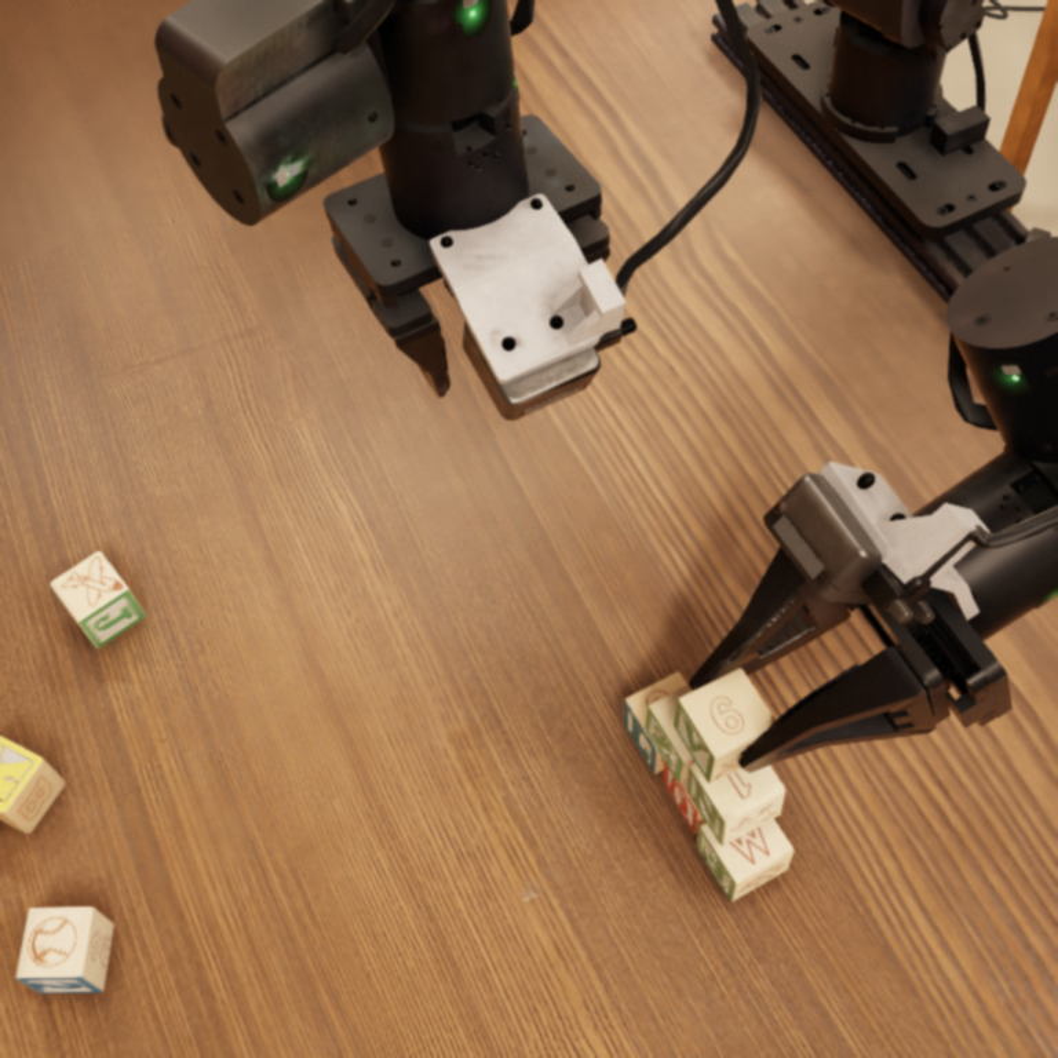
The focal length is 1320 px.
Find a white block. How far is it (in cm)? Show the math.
Pixel: (109, 597)
Endpoints: (74, 566), (122, 633)
Span in pixels = sqrt((122 - 74)^2 + (633 - 566)^2) = 82 px
Real span ≈ 4.2 cm
Distance = focal length * real span / span in pixels = 1320 * 4.2 / 82 = 67.6 cm
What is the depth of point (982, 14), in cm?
71.3
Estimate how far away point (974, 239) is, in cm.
76.5
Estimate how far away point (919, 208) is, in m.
0.74
